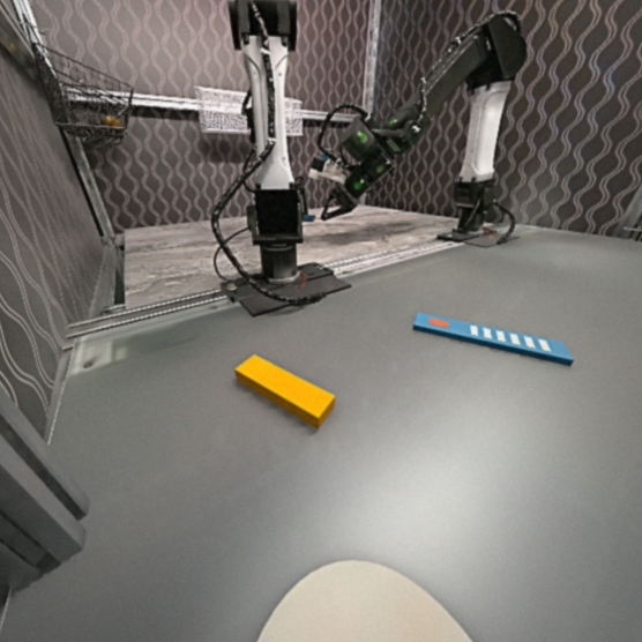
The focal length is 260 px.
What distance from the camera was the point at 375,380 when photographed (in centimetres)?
26.0

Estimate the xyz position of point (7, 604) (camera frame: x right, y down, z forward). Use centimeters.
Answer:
(-15.3, 13.6, 12.5)

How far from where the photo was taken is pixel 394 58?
1052 mm

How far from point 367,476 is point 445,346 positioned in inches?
7.17

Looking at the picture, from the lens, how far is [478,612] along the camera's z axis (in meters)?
0.135

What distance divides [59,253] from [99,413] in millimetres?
323

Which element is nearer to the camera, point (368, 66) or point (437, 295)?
point (437, 295)

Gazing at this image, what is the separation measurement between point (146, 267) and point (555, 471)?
2.226 feet

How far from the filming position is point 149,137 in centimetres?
82.1

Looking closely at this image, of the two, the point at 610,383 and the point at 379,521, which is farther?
the point at 610,383

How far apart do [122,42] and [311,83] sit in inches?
26.94

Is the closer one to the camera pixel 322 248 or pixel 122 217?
pixel 322 248

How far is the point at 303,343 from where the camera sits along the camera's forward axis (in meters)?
0.307

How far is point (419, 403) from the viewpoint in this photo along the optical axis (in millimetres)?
238

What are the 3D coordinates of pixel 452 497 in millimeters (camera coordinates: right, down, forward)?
(81, 109, 176)

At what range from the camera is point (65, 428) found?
0.663 ft

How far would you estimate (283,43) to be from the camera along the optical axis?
326 mm
